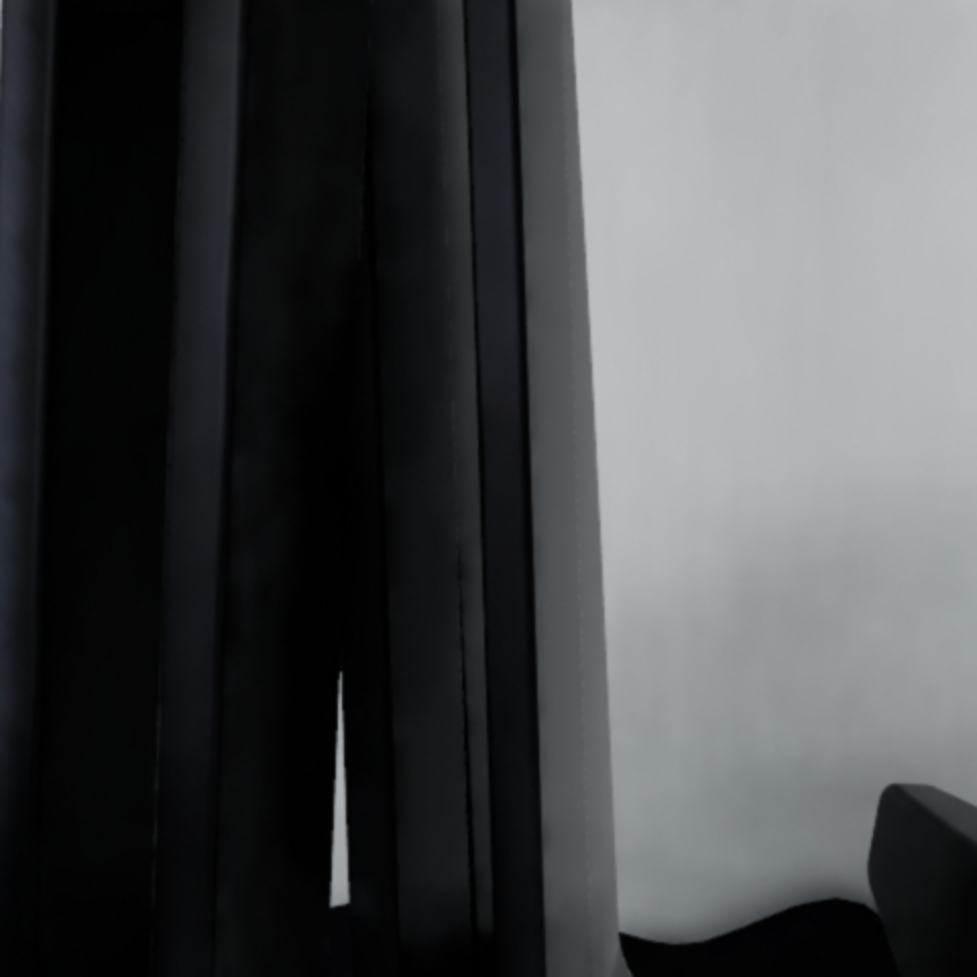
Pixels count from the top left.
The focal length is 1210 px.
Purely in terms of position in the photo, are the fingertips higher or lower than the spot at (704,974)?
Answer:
higher
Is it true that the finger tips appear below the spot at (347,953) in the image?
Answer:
no
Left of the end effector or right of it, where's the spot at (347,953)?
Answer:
left
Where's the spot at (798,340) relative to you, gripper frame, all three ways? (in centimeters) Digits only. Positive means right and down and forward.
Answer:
[+9.2, -1.5, +19.6]
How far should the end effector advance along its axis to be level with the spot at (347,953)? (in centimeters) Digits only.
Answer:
17.8
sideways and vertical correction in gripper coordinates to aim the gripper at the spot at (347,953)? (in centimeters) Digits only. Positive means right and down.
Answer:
[-2.3, +14.4]
